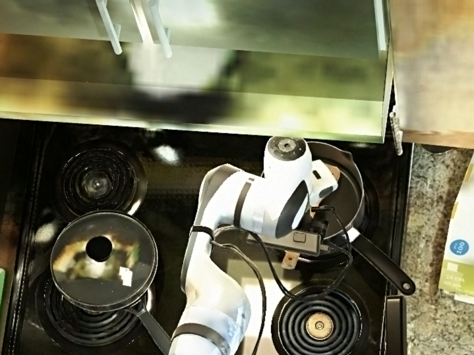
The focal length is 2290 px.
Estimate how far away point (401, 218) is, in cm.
450.7
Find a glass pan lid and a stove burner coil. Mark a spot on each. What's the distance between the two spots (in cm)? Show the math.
Glass pan lid: pixel (91, 249), depth ≈ 439.6 cm
Stove burner coil: pixel (97, 190), depth ≈ 455.4 cm
Difference in the image plane ≈ 11.4 cm
Depth difference = 455.4 - 439.6 = 15.8 cm
Total distance = sqrt(difference in the image plane^2 + depth difference^2) = sqrt(11.4^2 + 15.8^2) = 19.5 cm
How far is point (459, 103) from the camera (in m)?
3.782
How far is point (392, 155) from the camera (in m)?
4.558
